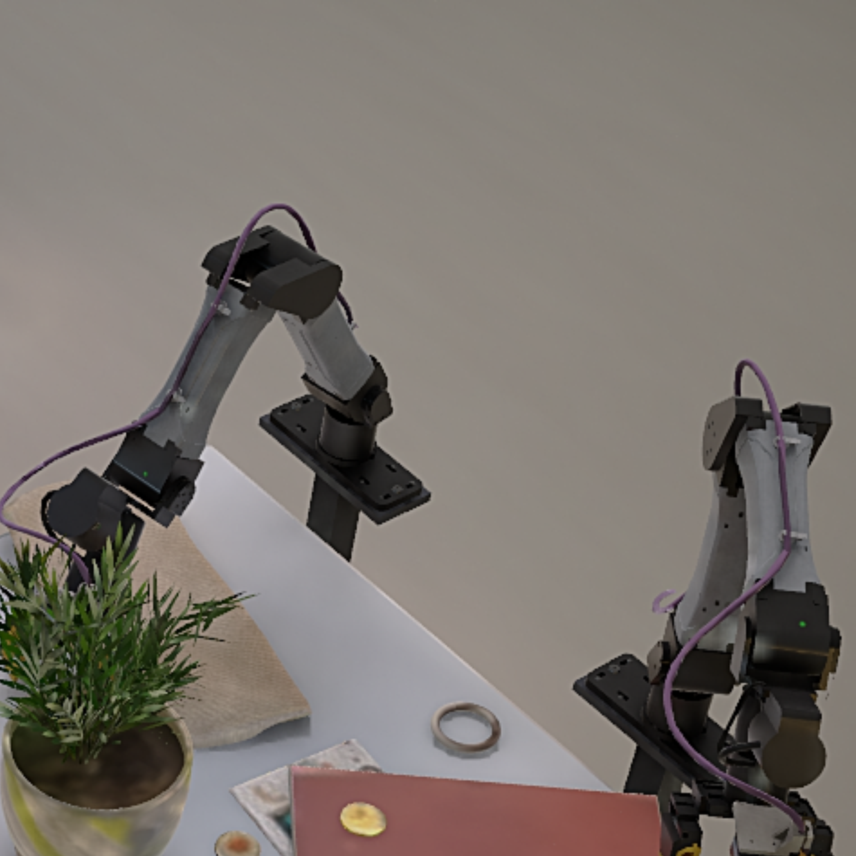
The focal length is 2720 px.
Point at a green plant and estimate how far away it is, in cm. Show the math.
Pixel: (127, 757)
Edges: (16, 847), (120, 534)
Apparent size = √((120 - 16)² + (847 - 534)²) = 330 px
Physical size ≈ 31.1 cm
Depth = focal length × physical size / apparent size = 2720 × 31.1 / 330 = 256.3 cm
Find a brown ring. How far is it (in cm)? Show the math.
Pixel: (485, 743)
Edges: (430, 727), (500, 727)
Apparent size = 500 - 430 = 70 px
Physical size ≈ 7.4 cm
Depth = focal length × physical size / apparent size = 2720 × 7.4 / 70 = 287.5 cm
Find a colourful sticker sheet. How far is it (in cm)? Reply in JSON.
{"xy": [269, 806], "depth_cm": 271.8}
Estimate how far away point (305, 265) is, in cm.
276.2
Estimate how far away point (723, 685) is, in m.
2.728
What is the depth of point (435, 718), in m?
2.825
